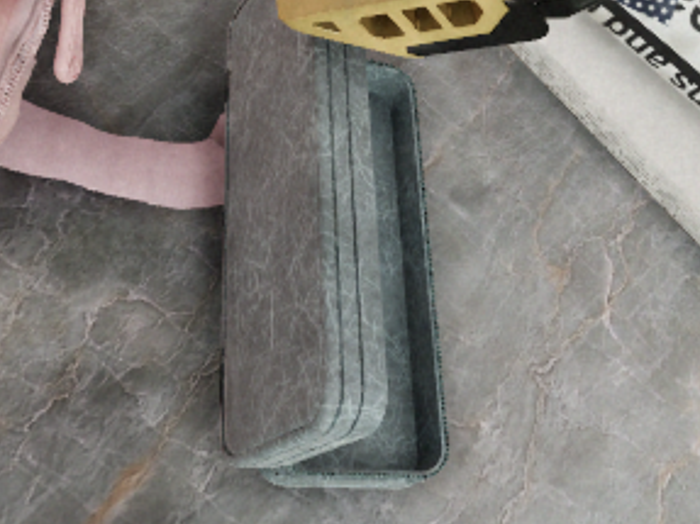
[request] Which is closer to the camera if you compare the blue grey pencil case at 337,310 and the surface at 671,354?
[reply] the blue grey pencil case at 337,310
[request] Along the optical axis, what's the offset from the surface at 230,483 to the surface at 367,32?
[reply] -4.5 centimetres
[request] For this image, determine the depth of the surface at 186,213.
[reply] 29.8 centimetres
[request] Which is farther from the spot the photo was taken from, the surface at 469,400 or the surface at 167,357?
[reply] the surface at 469,400
